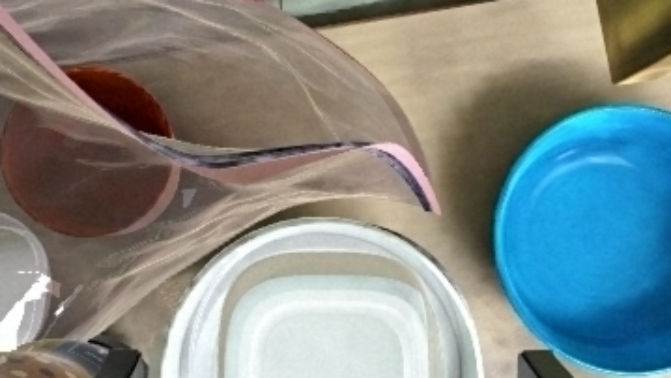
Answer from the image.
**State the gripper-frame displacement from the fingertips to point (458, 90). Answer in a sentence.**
0.070m to the right, 0.054m up and 0.211m forward to get there.

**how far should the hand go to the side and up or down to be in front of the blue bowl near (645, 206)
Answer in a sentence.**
It needs 0.157m to the right and 0.001m up.

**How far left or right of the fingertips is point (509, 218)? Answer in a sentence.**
It comes to 0.091m to the right.

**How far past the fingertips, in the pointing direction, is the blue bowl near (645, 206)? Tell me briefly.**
The blue bowl near (645, 206): 0.192m.

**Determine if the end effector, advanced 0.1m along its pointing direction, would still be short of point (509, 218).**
Yes.

